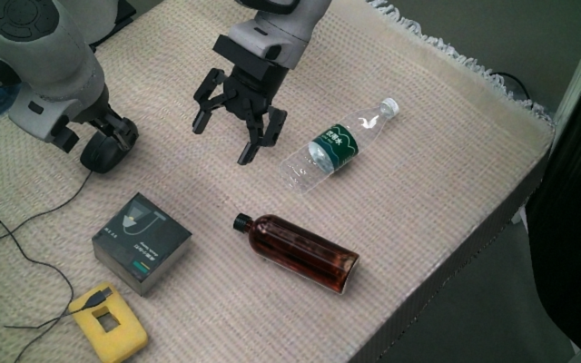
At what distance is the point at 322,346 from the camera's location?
3.665 ft

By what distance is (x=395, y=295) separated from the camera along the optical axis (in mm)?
1155

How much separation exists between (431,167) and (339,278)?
0.279 meters

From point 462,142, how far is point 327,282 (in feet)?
1.181

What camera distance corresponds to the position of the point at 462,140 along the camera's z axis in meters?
1.296

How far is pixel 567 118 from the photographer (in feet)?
5.326

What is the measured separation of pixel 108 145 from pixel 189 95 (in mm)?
178

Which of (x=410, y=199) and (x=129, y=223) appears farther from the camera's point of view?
(x=410, y=199)

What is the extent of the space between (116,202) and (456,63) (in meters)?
0.636

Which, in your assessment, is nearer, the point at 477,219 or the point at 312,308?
the point at 312,308

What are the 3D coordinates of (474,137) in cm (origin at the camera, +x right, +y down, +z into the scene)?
(30.7, -7.3, 129.8)

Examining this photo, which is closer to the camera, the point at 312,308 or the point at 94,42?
the point at 312,308

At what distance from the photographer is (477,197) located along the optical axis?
4.068ft

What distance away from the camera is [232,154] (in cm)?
128.6

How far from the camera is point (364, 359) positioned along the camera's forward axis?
1170 millimetres

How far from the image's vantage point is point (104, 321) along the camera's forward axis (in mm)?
1140

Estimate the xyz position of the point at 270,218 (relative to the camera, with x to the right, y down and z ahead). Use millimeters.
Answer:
(-30, 54, 1152)
